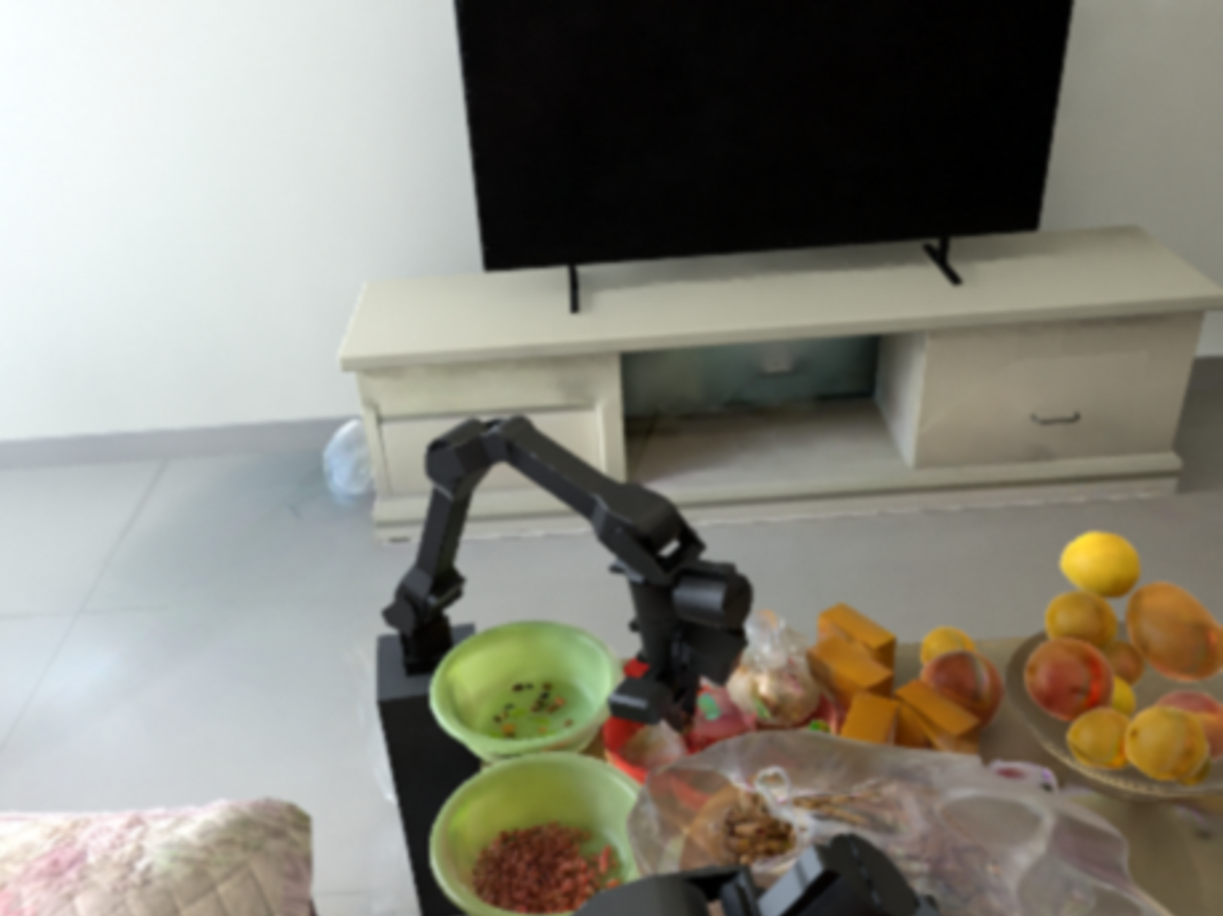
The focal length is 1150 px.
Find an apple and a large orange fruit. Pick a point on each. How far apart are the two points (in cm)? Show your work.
Apple: at (1152, 750), depth ≈ 114.0 cm
Large orange fruit: at (1179, 617), depth ≈ 127.8 cm
Offset across the image ≈ 15.8 cm
Depth offset = 127.8 - 114.0 = 13.8 cm
Distance = sqrt(offset across the image^2 + depth offset^2) = sqrt(15.8^2 + 13.8^2) = 21.0 cm
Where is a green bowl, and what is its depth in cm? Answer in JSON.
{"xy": [481, 696], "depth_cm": 149.1}
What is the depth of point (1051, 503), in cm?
258.8
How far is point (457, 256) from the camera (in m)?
2.808
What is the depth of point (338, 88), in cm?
260.0
